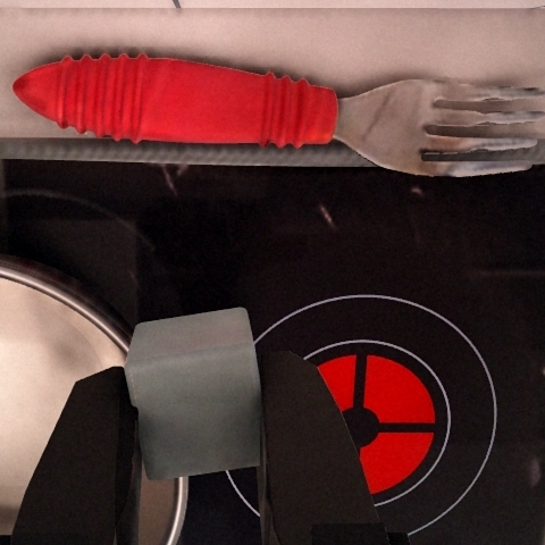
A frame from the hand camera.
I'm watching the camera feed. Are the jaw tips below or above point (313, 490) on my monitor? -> above
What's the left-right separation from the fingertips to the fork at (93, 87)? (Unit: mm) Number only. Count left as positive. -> 29
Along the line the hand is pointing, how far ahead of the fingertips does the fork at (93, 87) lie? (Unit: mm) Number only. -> 87
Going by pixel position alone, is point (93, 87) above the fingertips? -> yes
